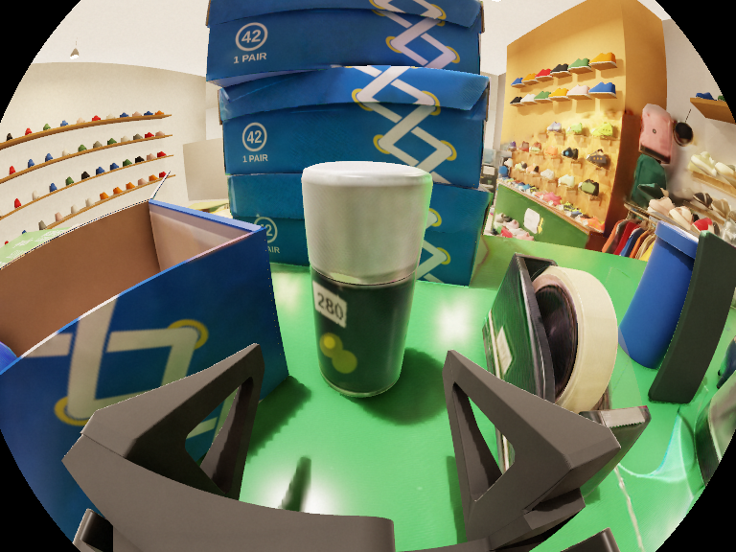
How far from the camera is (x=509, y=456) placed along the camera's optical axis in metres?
0.121

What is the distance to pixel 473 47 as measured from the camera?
22.7 centimetres

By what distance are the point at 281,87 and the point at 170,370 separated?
0.290m

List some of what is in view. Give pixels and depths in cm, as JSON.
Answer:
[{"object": "shoe box", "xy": [455, 109], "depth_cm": 23.3}, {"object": "spray can", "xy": [370, 338], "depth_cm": 15.3}]

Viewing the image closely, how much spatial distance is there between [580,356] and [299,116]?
1.061ft

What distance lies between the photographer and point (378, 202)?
0.113m

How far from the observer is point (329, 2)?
0.603 feet

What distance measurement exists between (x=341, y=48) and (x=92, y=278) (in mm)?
347

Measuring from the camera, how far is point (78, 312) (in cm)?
16.1

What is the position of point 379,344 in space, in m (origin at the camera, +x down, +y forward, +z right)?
(0.040, 0.157, 0.006)

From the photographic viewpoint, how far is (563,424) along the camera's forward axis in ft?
0.153

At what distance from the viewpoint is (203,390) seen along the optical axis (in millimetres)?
63

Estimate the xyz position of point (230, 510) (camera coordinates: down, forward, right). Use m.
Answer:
(0.037, 0.028, -0.022)

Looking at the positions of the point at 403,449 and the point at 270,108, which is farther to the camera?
the point at 270,108

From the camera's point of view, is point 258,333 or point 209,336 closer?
point 209,336

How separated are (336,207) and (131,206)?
24.2 cm

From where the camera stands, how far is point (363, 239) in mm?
122

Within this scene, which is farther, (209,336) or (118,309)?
(209,336)
